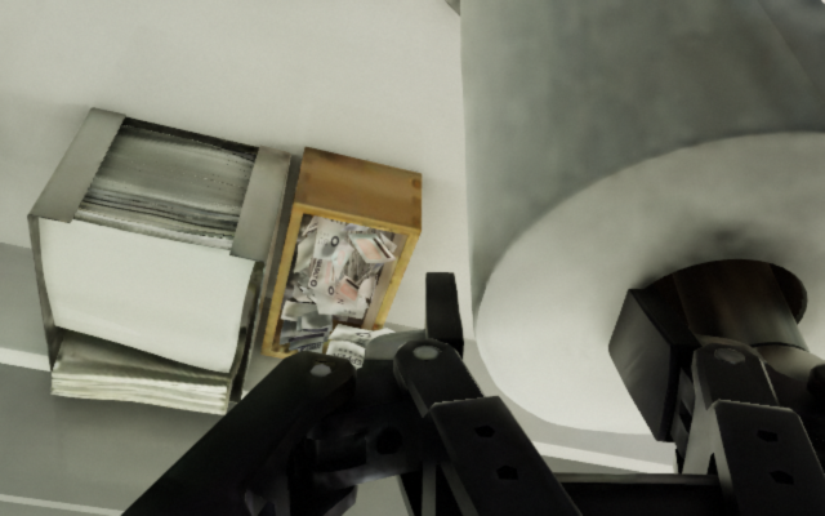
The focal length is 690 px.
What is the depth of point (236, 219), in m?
0.448
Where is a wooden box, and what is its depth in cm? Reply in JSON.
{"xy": [288, 334], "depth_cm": 57.4}
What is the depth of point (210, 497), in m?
0.089
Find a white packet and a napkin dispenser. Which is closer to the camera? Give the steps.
White packet: pixel (343, 306), depth ≈ 54.3 cm
Napkin dispenser: pixel (83, 270), depth ≈ 44.3 cm
Depths: 44.3 < 54.3
Closer: napkin dispenser
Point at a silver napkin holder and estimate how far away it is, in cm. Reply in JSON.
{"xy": [98, 130], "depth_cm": 46.3}
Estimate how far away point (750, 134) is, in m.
0.127
